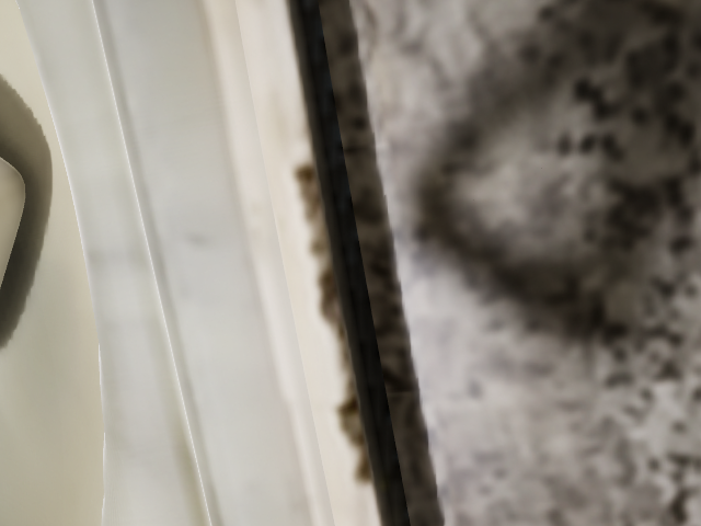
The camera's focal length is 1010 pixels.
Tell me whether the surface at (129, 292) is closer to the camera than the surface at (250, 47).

Nope

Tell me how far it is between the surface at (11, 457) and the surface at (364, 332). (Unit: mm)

253

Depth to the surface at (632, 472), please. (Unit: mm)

175

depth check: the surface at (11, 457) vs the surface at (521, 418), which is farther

surface at (11, 457)

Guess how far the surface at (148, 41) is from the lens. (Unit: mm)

165

